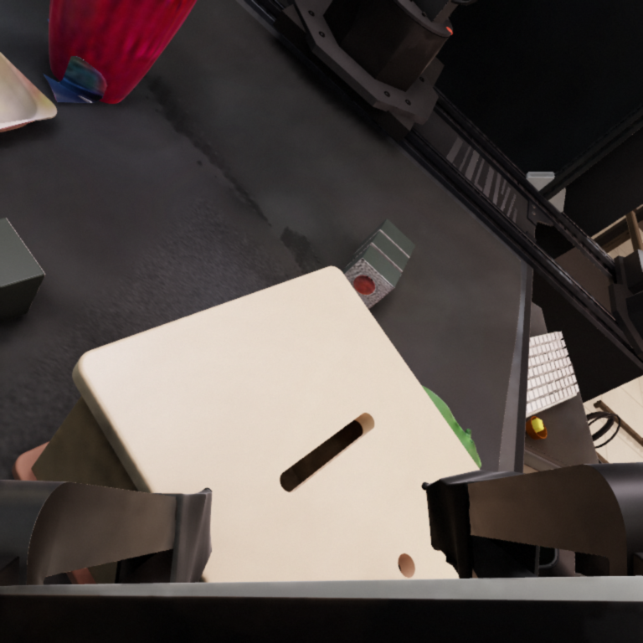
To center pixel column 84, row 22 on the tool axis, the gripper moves 147 millimetres left and 231 millimetres up.
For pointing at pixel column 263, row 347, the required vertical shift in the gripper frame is up.
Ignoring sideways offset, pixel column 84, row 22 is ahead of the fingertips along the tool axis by 214 millimetres.
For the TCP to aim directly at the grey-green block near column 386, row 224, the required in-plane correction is 56 millimetres right and 128 millimetres up.
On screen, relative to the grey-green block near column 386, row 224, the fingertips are lower.
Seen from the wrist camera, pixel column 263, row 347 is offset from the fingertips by 23 millimetres left.
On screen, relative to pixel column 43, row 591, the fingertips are higher.
